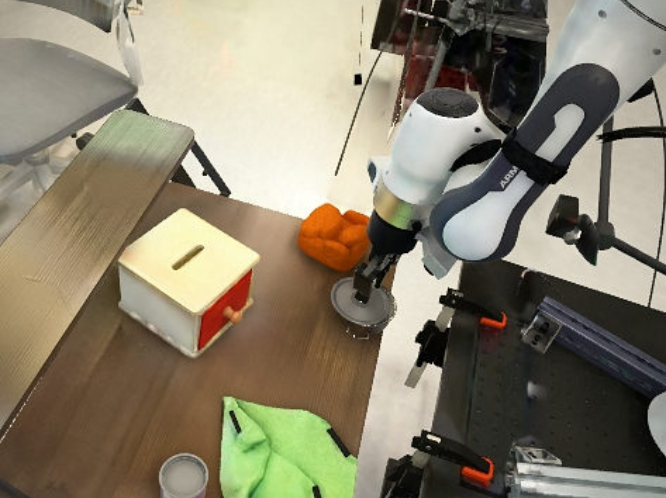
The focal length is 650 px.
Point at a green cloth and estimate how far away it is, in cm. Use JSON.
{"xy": [287, 491], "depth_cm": 83.9}
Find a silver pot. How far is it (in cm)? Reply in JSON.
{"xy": [383, 325], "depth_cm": 103.8}
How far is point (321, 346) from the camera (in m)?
1.01
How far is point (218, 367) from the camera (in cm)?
95.8
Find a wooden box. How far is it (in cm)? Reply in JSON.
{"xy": [179, 301], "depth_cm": 88.5}
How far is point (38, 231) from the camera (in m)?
0.90
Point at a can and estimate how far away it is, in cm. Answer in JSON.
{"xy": [179, 491], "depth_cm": 77.8}
